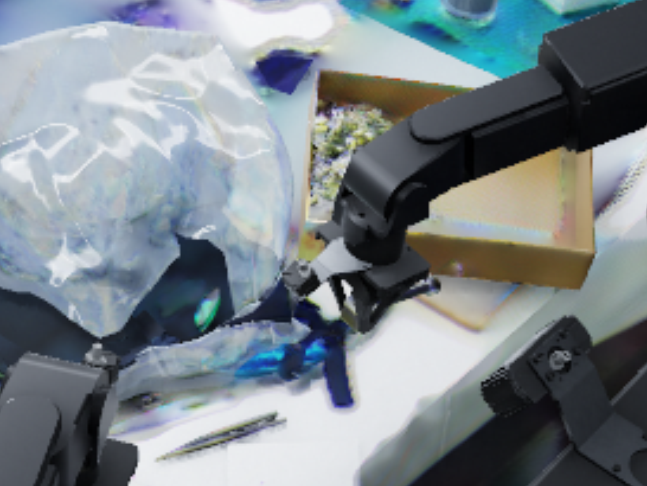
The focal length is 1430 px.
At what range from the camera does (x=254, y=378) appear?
148.8 centimetres

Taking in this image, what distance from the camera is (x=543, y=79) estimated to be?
1.341 metres

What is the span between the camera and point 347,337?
1.562m

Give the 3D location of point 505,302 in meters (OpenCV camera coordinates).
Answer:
(0.208, 0.067, 1.645)

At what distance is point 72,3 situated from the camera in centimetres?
199.6

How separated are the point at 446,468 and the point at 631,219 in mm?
830

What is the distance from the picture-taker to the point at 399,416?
1486mm

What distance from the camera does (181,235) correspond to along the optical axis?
1.601 meters

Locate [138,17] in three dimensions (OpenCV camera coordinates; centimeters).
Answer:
(-26.1, -31.8, 199.2)

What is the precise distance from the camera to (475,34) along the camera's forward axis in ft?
6.843

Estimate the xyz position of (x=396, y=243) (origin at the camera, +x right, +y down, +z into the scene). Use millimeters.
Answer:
(69, 0, 1348)

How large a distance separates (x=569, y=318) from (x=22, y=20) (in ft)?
3.714

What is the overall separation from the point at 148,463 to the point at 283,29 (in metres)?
0.825

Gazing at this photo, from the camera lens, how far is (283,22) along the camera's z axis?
2038 millimetres

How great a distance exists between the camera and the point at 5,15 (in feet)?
6.392
